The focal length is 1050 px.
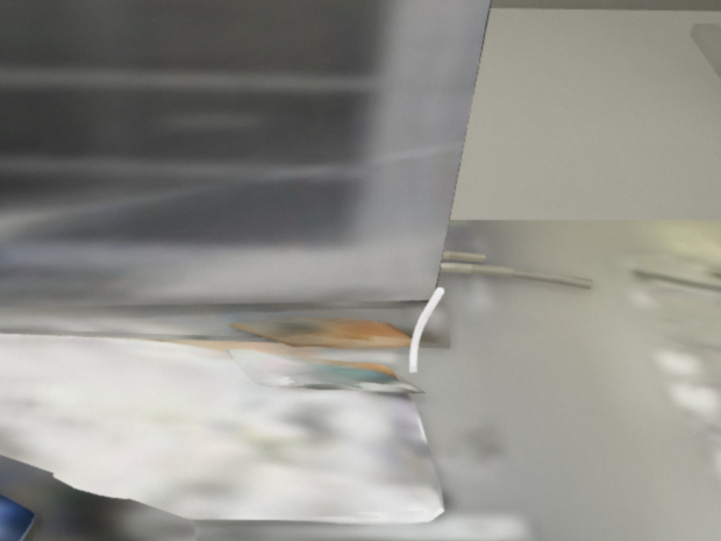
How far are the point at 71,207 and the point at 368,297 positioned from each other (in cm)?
27.8

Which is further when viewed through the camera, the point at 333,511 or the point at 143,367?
the point at 143,367

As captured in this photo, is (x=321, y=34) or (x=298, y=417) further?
(x=298, y=417)

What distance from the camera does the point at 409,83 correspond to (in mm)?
805

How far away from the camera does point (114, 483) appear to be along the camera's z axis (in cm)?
77.4

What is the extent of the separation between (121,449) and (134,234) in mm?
179

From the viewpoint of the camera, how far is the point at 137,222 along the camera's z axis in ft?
2.798

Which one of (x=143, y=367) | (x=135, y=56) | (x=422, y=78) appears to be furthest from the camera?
(x=143, y=367)

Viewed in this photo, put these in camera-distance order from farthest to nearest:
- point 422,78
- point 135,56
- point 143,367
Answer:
1. point 143,367
2. point 422,78
3. point 135,56

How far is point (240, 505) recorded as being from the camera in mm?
776

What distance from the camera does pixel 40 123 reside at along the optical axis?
77.4 centimetres

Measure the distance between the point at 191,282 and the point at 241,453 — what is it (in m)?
0.172

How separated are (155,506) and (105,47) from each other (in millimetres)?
334

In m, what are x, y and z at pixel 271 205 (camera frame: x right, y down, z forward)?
(-0.073, -0.053, 0.864)

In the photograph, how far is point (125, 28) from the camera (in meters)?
0.733

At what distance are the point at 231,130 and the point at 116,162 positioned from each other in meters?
0.093

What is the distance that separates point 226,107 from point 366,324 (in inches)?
9.70

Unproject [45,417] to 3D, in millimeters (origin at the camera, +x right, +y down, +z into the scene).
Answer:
(-250, 116, 820)

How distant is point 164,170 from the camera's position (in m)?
0.822

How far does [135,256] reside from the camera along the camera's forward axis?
2.877ft

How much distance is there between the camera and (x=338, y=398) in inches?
34.28

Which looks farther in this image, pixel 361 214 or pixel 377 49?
pixel 361 214

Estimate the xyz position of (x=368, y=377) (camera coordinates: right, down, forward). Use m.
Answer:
(0.006, 0.090, 0.884)
